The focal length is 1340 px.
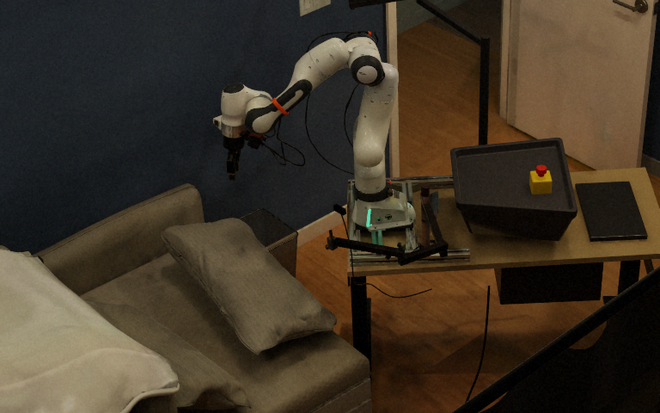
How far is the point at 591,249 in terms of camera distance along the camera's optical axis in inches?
186.11

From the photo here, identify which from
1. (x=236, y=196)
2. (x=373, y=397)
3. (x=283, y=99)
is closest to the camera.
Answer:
(x=283, y=99)

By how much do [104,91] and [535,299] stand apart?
5.766 feet

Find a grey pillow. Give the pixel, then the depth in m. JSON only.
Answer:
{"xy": [210, 252], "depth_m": 4.891}

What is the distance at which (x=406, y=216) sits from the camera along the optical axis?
4.833 meters

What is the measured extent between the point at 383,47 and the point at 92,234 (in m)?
1.602

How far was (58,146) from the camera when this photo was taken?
4914mm

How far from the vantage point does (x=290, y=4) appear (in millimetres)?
5390

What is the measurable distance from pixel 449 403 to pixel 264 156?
131.7cm

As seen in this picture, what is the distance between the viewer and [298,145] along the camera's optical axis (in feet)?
18.956

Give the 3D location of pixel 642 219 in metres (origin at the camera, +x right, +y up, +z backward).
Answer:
(1.124, -0.048, -4.821)

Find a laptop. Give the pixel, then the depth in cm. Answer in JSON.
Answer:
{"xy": [614, 212], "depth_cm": 486.3}

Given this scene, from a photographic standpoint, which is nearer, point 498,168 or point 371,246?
point 371,246

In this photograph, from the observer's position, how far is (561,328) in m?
5.492

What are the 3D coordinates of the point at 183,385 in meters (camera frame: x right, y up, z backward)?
(-0.471, -0.573, -4.304)

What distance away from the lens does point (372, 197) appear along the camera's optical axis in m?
4.763

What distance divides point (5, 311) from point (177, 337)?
1.971ft

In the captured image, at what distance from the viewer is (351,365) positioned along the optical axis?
4.749 metres

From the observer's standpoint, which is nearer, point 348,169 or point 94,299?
point 94,299
